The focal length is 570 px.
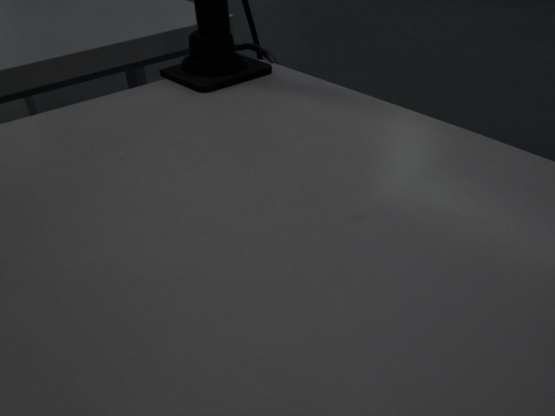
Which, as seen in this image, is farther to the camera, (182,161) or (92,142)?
(92,142)

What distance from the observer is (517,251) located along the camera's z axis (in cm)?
25.7

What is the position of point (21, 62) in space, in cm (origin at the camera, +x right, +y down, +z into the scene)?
(-24.7, -14.1, 54.7)

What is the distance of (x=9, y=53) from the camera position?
1.881 ft

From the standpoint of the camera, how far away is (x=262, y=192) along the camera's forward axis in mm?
314

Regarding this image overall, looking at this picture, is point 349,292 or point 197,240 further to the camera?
point 197,240

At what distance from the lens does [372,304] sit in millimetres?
233

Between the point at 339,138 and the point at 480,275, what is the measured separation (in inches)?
5.90

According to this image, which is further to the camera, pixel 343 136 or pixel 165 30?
pixel 165 30

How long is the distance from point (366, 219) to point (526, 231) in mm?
76

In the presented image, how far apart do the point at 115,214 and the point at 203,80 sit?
0.188 meters

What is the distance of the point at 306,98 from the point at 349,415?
28.3 centimetres

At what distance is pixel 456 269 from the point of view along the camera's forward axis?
249mm

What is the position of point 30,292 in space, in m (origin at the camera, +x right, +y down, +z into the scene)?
(-0.110, 0.038, 0.252)

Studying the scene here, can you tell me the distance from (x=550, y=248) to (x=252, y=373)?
0.489 feet

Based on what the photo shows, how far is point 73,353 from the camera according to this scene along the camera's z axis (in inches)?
8.63

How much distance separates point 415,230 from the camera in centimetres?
27.5

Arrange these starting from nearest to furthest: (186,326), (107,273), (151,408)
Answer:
(151,408)
(186,326)
(107,273)

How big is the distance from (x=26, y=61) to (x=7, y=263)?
1.127ft

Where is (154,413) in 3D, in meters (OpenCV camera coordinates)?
(-0.042, 0.070, 0.194)

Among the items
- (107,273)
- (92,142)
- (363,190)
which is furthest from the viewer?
(92,142)

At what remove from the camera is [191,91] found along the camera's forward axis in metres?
0.453

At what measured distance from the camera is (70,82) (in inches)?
24.73
